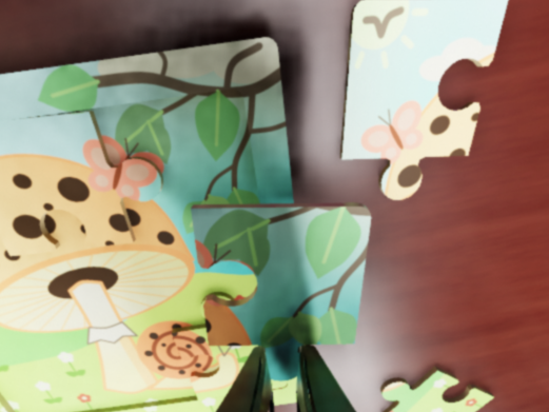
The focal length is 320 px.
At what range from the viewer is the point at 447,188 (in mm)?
111

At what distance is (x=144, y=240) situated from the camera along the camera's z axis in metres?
0.107

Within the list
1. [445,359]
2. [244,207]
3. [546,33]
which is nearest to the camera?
[244,207]

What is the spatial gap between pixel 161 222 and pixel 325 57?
0.071 metres

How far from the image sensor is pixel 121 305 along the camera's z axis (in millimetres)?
116

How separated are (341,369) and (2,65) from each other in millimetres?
162

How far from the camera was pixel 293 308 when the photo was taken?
0.081m

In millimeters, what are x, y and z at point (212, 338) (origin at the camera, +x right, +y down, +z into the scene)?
(-17, 37, 84)

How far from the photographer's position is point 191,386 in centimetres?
13.4

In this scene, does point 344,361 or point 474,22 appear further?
point 344,361

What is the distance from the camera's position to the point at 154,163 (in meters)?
0.098

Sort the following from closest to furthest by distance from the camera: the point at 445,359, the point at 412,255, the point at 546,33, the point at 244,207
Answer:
the point at 244,207, the point at 546,33, the point at 412,255, the point at 445,359

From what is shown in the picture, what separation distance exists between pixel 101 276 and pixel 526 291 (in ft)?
0.551

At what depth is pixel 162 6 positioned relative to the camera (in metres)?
0.088

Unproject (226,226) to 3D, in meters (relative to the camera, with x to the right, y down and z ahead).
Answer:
(-0.011, 0.005, 0.073)

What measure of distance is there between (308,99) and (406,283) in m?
0.080

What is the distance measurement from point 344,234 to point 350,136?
38mm

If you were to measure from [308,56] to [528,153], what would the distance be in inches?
3.15

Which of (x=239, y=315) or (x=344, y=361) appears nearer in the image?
(x=239, y=315)

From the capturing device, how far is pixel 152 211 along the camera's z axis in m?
0.104

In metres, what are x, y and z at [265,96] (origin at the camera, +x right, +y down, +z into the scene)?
(-0.003, -0.029, 0.091)

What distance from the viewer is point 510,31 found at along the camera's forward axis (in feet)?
0.311

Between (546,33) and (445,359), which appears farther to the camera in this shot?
(445,359)
